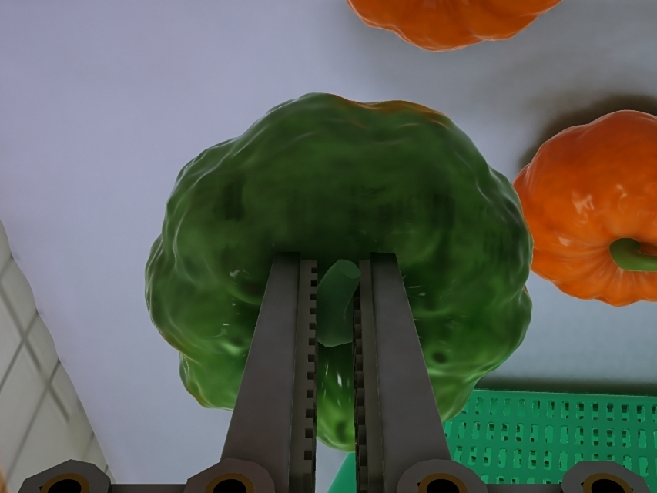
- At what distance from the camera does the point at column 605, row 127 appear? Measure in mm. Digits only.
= 310
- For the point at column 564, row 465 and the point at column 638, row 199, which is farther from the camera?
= point at column 564, row 465
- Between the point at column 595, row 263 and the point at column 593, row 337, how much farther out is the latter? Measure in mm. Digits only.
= 112
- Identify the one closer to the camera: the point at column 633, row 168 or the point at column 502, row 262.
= point at column 502, row 262
